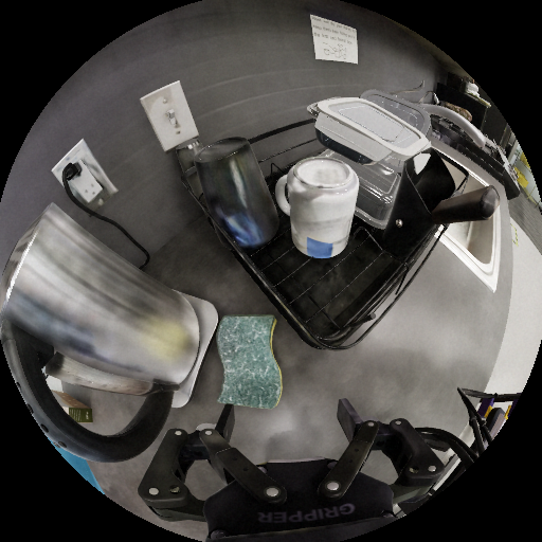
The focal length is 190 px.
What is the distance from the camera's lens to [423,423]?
13.5 cm

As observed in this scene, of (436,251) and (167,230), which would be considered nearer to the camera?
(436,251)

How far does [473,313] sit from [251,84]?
1.827 ft

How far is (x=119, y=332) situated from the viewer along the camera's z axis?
11.4 centimetres

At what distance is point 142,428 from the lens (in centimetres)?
9.9

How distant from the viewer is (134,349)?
0.128 metres

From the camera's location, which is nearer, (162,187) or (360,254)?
(360,254)

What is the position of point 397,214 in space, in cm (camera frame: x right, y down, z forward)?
(13.8, -6.2, 17.3)

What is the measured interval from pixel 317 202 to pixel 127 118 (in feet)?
0.968

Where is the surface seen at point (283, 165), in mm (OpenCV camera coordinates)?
(30, -261, 427)

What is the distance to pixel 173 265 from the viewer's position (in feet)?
1.061

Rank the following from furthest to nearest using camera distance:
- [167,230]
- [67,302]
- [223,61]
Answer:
[167,230], [223,61], [67,302]

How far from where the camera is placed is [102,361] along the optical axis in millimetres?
99

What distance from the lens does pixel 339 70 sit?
281 mm

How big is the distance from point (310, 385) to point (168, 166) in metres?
0.389

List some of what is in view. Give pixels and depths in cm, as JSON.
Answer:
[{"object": "black wire dish rack", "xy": [361, 315], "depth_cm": 15.0}, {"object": "white mug", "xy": [320, 210], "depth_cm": 16.3}, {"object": "silver metal kettle", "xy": [119, 328], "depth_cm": 11.4}, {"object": "utensil handle", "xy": [455, 208], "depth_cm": 9.3}, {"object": "dark cup", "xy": [249, 220], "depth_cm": 21.2}]

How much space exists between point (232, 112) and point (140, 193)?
216 mm

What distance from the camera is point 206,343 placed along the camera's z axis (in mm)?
229
